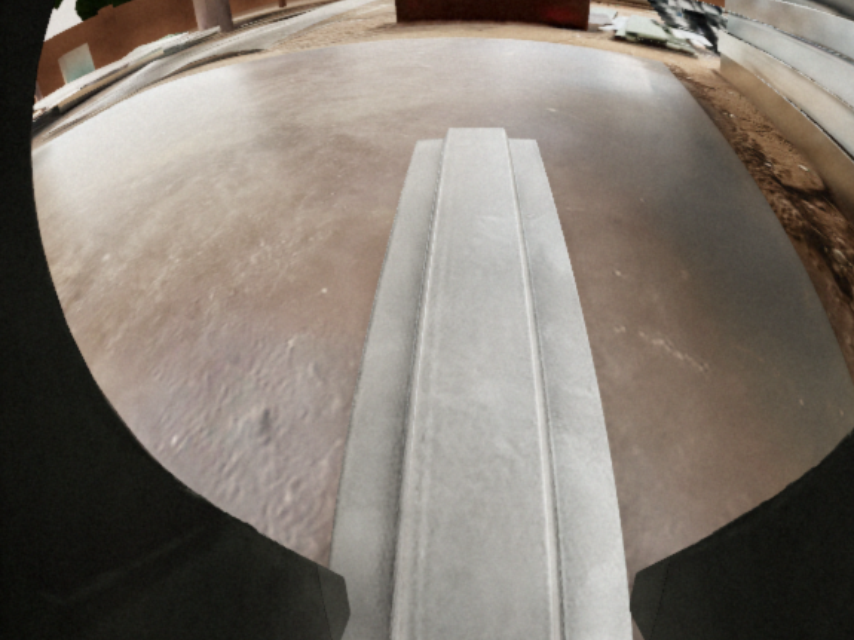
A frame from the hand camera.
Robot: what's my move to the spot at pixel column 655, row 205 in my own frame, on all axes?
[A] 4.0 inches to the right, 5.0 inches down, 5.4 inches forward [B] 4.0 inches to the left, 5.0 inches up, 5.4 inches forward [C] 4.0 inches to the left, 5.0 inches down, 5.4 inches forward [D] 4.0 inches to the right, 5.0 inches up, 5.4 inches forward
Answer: [D] 4.0 inches to the right, 5.0 inches up, 5.4 inches forward
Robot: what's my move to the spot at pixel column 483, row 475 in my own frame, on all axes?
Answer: 0.0 inches to the left, 0.5 inches up, 1.2 inches forward.
